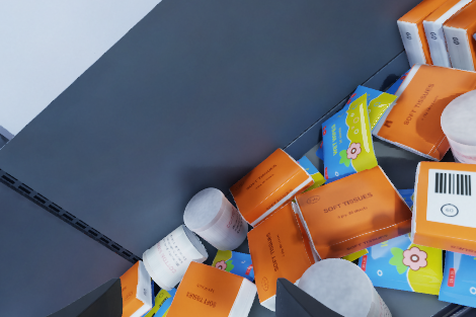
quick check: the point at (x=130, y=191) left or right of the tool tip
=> left
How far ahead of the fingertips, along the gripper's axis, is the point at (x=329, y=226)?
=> 260 mm
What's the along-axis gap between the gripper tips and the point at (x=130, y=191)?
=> 378 mm
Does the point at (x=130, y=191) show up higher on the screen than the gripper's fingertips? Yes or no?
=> yes
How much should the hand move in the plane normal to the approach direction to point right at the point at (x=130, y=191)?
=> 115 mm to the left, then 114 mm down
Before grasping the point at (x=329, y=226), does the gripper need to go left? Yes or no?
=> no
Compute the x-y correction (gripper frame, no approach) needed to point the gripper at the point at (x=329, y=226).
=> 149 mm to the right, then 110 mm down
